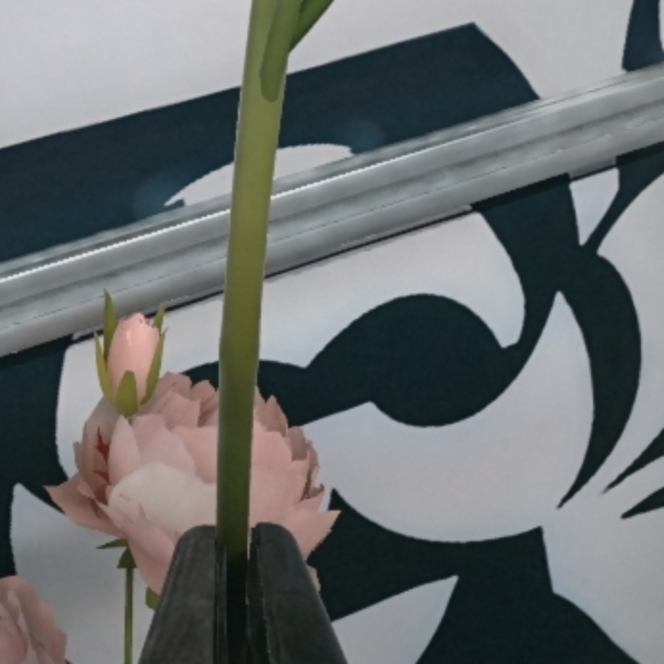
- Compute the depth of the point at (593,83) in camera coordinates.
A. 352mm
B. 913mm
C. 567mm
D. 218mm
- A
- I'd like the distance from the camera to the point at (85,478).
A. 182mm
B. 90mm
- A
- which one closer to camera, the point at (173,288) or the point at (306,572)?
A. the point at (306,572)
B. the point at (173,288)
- A
